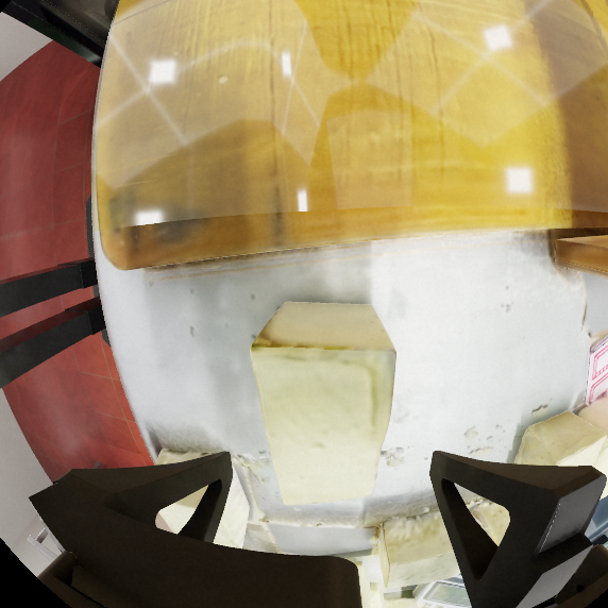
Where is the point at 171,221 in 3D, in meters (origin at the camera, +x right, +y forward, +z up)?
(-0.070, 0.137, 0.041)

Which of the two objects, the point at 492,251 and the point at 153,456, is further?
the point at 153,456

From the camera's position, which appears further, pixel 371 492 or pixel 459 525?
pixel 371 492

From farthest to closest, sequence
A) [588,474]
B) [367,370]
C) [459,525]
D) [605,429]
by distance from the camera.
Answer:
[605,429]
[367,370]
[459,525]
[588,474]

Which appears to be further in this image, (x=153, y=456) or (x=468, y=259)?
(x=153, y=456)

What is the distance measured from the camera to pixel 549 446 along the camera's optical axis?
6.26 inches

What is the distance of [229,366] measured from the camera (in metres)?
0.191

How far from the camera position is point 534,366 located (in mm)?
178

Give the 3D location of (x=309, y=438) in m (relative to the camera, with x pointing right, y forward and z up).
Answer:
(0.002, 0.137, -0.069)

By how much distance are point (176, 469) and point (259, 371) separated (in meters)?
0.060

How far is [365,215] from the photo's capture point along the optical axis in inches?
5.14

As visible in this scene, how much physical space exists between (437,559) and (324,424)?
0.212 metres

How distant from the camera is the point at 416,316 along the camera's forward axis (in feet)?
0.565

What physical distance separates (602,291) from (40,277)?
72.4cm

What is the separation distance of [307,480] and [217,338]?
106 mm

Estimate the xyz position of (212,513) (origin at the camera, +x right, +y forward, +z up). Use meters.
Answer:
(-0.037, 0.089, -0.082)

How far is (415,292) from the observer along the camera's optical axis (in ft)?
0.552

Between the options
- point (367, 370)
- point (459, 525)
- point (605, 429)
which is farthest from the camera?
point (605, 429)

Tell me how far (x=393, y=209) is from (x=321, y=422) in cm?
10.8

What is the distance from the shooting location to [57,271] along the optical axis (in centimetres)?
38.2

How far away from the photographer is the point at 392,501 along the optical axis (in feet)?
0.735

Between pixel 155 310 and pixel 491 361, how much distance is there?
9.53 inches

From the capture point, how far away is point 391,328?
176 mm
